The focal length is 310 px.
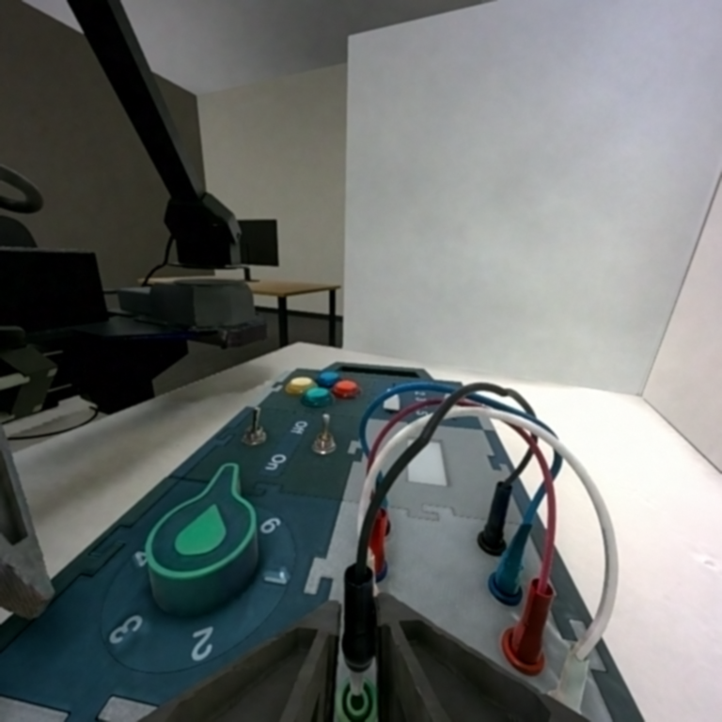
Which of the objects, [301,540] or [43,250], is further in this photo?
[43,250]

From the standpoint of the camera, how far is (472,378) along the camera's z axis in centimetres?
62.5

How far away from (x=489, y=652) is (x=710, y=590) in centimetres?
24.5

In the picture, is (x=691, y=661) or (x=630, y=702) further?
(x=691, y=661)

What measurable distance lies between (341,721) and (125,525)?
5.20 inches

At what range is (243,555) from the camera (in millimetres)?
127

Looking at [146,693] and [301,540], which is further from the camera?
[301,540]

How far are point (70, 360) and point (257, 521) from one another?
47.6 cm

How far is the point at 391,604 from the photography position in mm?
75

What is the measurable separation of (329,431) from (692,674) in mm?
258

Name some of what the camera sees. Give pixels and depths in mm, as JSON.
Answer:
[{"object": "black wire plug", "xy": [354, 625], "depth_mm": 75}, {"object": "white wire", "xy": [609, 548], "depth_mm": 83}, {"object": "pinkish-red wire", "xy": [541, 461], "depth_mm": 106}, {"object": "red wire plug", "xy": [524, 647], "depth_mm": 106}, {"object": "blue wire", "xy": [409, 388], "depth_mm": 119}]

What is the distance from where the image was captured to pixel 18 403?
15.1cm

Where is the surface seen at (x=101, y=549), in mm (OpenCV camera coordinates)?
(-120, 87, 144)

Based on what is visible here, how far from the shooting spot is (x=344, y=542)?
0.153 meters

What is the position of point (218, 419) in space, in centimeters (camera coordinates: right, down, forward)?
(-19.7, 8.1, 43.4)

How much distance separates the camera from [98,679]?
101 millimetres

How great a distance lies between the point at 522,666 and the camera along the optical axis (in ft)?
0.350

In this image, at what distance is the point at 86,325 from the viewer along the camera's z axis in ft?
1.535
